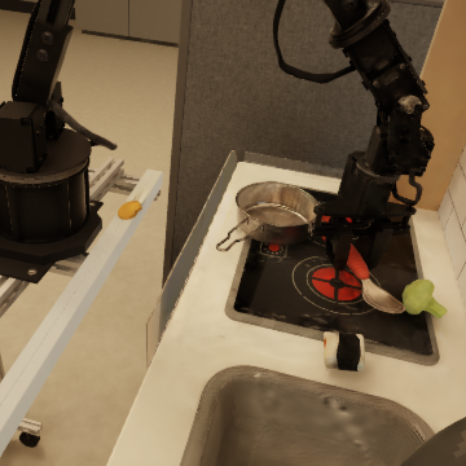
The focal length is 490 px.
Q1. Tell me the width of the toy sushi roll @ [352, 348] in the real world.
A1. The real-world width of the toy sushi roll @ [352, 348] is close to 32 mm.

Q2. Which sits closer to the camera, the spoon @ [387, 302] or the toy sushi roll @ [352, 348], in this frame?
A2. Comparing the spoon @ [387, 302] with the toy sushi roll @ [352, 348], the nearer to the camera is the toy sushi roll.

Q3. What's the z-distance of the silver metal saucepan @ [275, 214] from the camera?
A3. In this image, the depth of the silver metal saucepan @ [275, 214] is roughly 604 mm.

